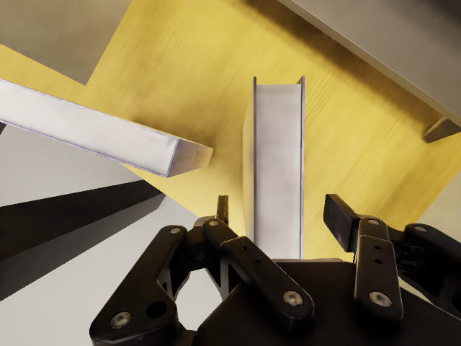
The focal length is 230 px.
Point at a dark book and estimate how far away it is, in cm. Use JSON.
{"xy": [280, 234], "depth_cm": 17.1}
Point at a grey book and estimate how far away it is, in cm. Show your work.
Location: (119, 143)
Edge pixels: (93, 153), (107, 113)
Size in the image = sqrt((107 - 93)**2 + (153 - 113)**2) = 42 px
Physical size ~ 3.4 cm
Depth = focal length * physical size / size in the image = 230 * 3.4 / 42 = 18.6 cm
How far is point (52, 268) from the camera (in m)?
0.503
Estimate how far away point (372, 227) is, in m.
0.110
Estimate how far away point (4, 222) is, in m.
0.405
